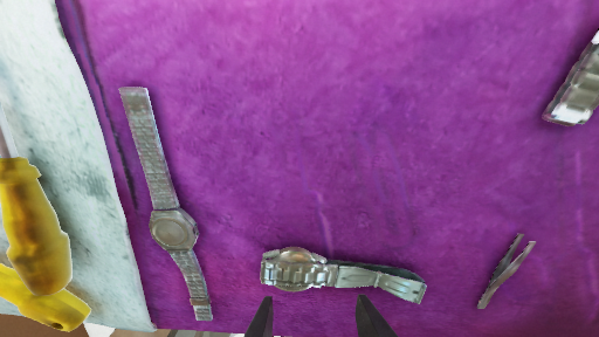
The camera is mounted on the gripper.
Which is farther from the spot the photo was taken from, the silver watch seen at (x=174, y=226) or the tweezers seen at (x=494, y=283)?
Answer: the tweezers
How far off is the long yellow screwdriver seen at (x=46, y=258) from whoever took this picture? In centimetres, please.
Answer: 13cm
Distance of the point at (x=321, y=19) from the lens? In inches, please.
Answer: 4in
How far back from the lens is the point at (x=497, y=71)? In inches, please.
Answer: 4in
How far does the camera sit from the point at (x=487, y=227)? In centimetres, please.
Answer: 15cm
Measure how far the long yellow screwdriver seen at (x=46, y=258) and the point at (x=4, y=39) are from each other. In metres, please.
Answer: 0.13m
